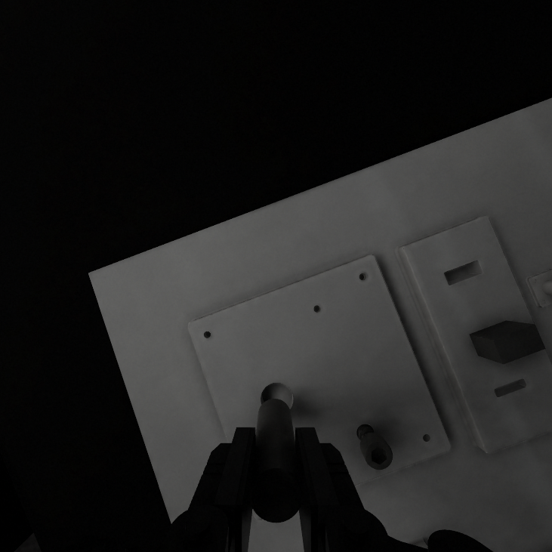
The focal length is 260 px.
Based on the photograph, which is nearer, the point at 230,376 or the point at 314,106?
the point at 230,376

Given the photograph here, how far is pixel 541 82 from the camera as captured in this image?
162 millimetres

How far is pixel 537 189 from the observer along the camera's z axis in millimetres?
152

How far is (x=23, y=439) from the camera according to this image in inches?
6.17

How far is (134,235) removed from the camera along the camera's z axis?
162mm

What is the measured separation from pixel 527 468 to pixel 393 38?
0.862 feet

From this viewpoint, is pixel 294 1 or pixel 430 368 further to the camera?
pixel 294 1

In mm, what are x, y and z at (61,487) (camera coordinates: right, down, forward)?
(-127, 126, 155)

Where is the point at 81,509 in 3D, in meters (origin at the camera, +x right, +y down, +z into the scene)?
(-0.115, 0.138, 0.154)

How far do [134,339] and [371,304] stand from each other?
13.6 cm

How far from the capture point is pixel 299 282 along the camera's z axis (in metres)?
0.14

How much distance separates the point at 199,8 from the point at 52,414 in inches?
10.61

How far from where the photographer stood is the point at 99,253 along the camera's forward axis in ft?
0.53

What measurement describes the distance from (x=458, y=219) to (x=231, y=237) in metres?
0.13

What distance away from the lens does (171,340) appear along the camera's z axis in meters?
0.15

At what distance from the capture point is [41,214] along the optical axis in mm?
164
